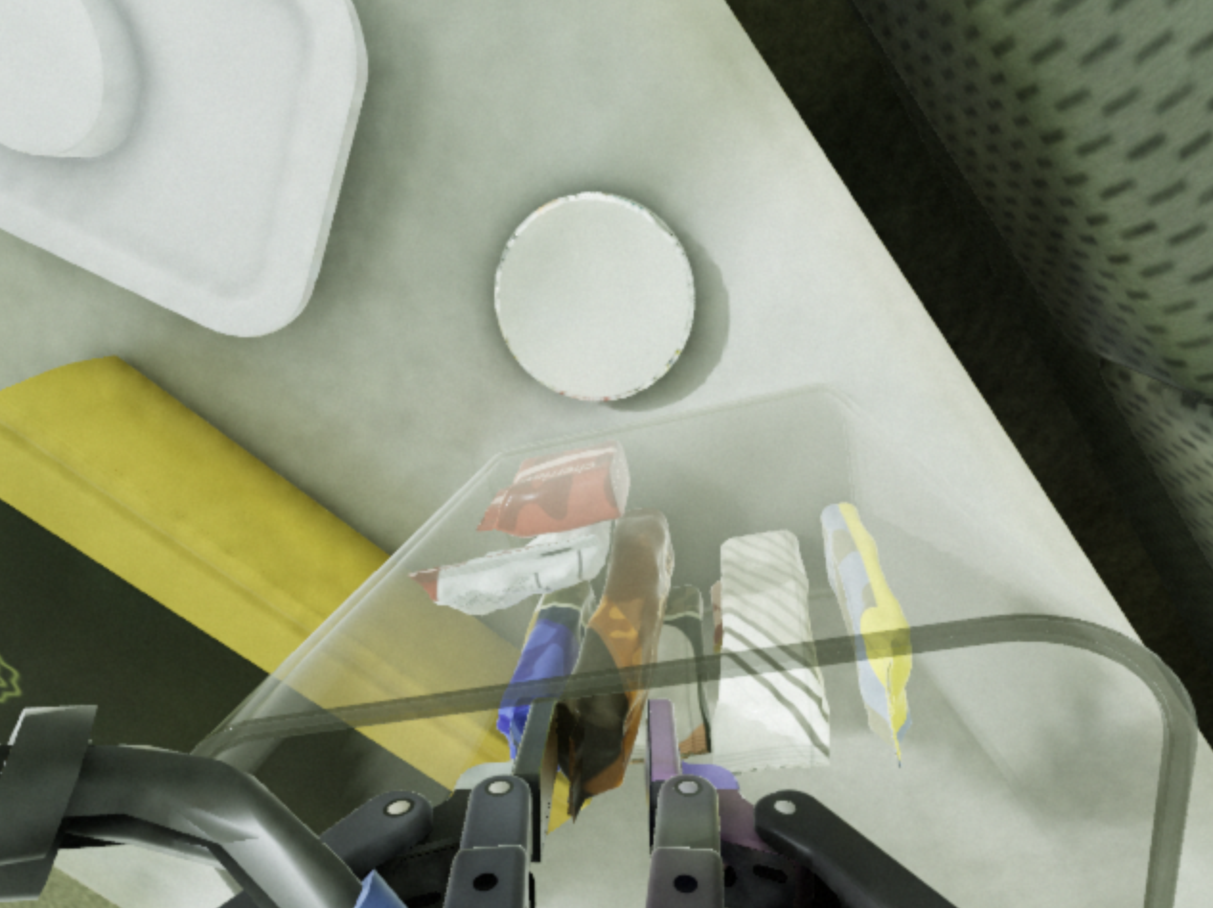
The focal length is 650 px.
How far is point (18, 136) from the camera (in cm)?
17.1
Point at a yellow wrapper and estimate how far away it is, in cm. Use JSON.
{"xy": [890, 688], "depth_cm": 16.2}
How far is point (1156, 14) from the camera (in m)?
0.209
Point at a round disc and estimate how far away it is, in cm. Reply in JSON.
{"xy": [564, 278], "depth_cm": 20.3}
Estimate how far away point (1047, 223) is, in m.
0.297
